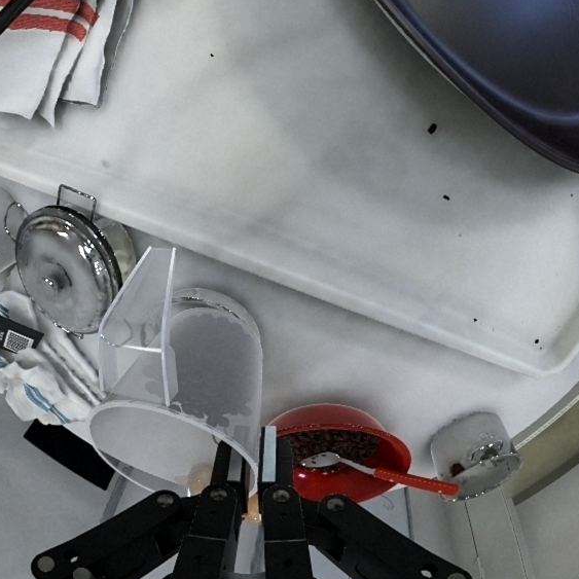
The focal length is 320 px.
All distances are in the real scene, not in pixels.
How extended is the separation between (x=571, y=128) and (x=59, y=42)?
1.164 feet

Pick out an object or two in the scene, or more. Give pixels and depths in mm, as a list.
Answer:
- pot lid [71, 282]: 178 mm
- red bowl [324, 414]: 250 mm
- red-handled spoon [428, 483]: 240 mm
- clear plastic cup [155, 409]: 100 mm

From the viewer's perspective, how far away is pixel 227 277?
0.755 ft

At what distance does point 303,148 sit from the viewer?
17.9 cm

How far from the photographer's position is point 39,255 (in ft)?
0.557

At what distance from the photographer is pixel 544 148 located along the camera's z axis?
116 millimetres

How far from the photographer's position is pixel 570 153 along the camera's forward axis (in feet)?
0.424

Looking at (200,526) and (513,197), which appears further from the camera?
(513,197)

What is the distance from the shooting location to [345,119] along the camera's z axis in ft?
0.554

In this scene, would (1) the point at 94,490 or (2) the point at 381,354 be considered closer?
(2) the point at 381,354

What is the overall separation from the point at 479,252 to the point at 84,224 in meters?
0.268

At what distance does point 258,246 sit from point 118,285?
0.327ft

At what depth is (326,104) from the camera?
0.165 m

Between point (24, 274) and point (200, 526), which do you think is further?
point (24, 274)

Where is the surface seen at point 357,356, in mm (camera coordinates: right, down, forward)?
(57, 56, 260)

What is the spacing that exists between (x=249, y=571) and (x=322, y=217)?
2.505 ft

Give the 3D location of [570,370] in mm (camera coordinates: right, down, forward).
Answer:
(332, 99, 269)

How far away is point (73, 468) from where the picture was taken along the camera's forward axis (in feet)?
1.489
